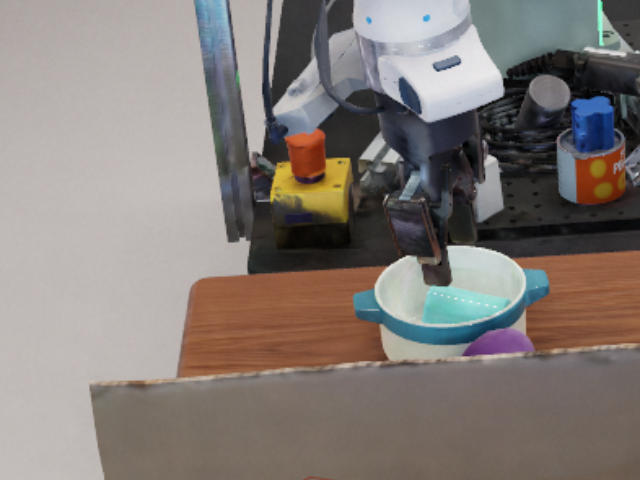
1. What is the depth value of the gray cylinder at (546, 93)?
2.00 meters from the camera.
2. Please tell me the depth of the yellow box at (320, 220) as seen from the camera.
Somewhere near 1.92 meters.
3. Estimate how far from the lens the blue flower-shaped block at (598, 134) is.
Around 1.91 meters.
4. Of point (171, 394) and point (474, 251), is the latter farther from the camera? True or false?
True.
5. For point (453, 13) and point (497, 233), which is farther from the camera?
Point (497, 233) is the farther one.
